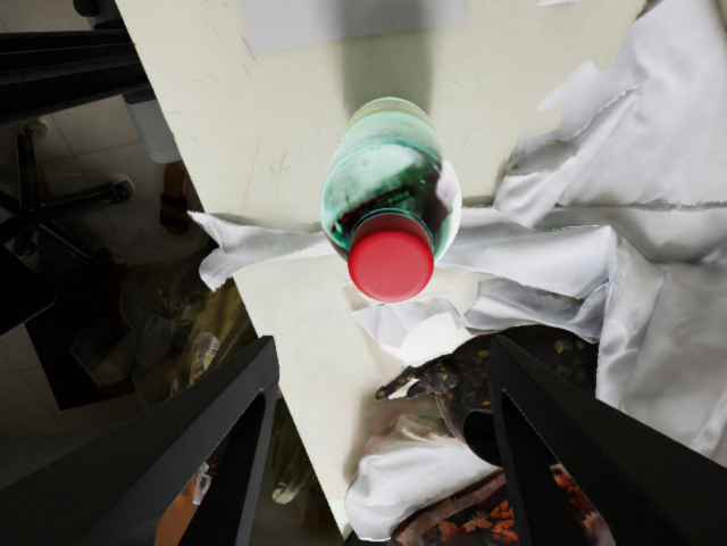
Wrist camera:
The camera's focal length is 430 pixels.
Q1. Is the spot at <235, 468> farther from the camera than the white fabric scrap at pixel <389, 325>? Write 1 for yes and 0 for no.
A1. 0

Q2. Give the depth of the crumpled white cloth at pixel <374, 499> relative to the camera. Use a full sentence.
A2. From the lens, the crumpled white cloth at pixel <374, 499> is about 49.8 centimeters away.

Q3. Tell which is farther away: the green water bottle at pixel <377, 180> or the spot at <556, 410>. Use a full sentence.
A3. In this photo, of the green water bottle at pixel <377, 180> and the spot at <556, 410>, the more distant one is the green water bottle at pixel <377, 180>.

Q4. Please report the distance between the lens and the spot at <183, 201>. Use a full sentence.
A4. The spot at <183, 201> appears at a camera distance of 132.1 centimeters.

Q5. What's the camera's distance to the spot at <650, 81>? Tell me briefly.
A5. The depth of the spot at <650, 81> is 29.3 centimeters.

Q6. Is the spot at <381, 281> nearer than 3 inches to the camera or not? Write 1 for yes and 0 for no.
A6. 0

